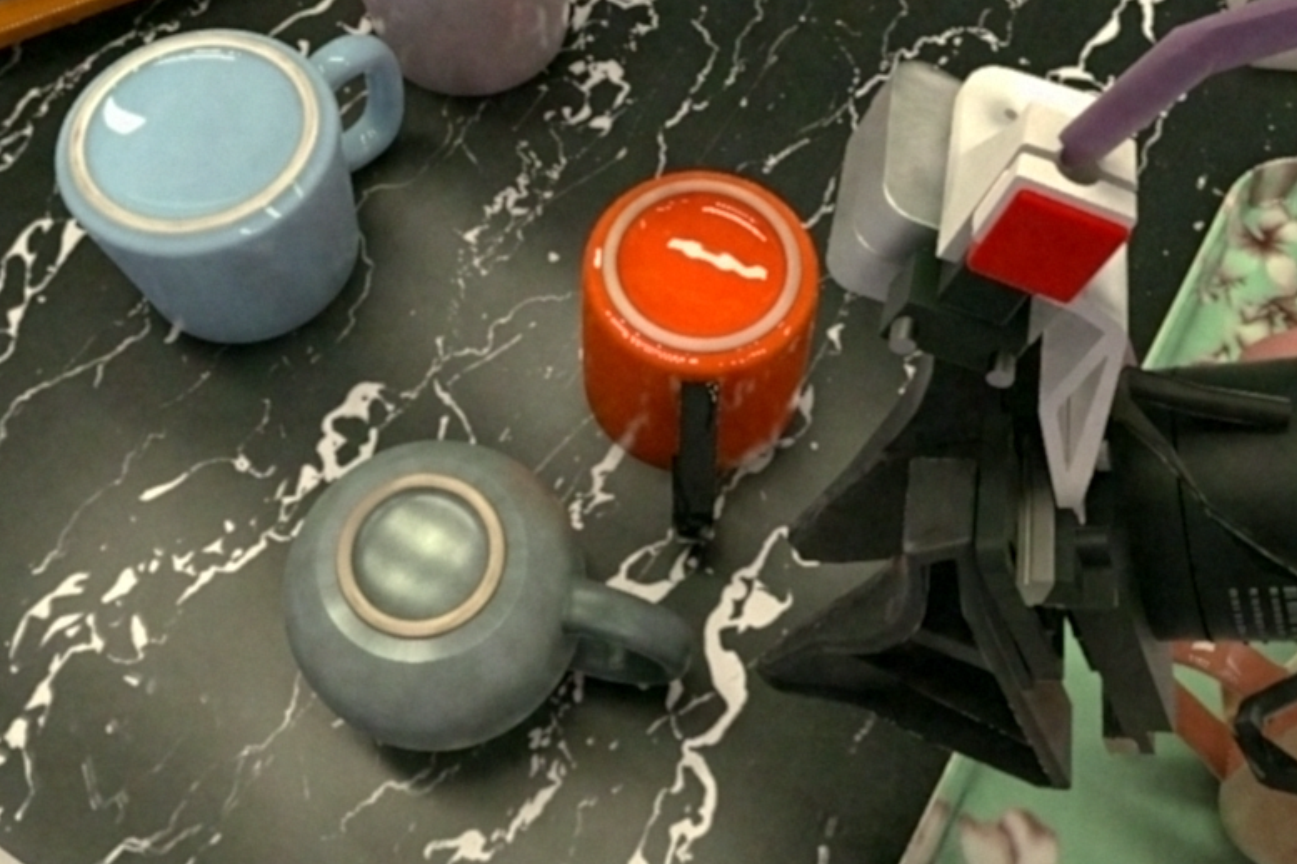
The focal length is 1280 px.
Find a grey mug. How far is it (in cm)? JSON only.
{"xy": [402, 604], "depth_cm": 38.5}
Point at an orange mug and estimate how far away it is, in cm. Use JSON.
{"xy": [716, 341], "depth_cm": 42.9}
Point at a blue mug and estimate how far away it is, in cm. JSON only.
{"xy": [175, 172], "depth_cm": 47.0}
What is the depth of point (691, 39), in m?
0.611
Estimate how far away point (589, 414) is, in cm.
51.1
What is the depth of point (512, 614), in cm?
38.6
